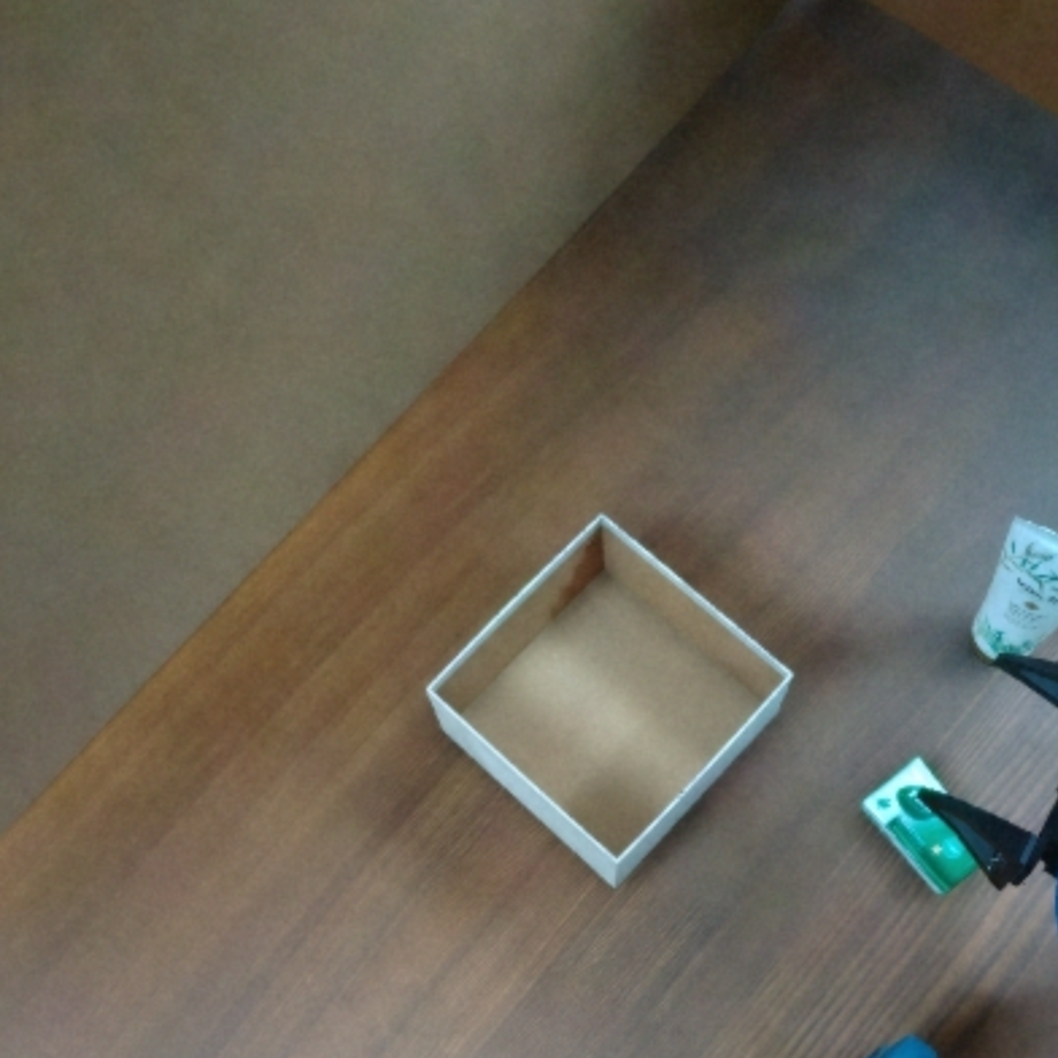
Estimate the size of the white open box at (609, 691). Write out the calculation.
Actual size: about 19.8 cm
Endpoints: (514, 795), (698, 595)
Apparent size = sqrt((698 - 514)^2 + (795 - 595)^2) = 272 px
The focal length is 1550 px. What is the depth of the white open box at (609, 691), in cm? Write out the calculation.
Distance from the camera = focal length * actual size / apparent size = 1550 * 19.8 / 272 = 112.8 cm
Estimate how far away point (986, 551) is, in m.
1.228
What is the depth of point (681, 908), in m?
1.143
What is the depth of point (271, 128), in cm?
89.5
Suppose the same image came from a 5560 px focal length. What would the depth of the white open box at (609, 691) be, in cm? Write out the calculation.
Distance from the camera = focal length * actual size / apparent size = 5560 * 19.8 / 272 = 404.7 cm
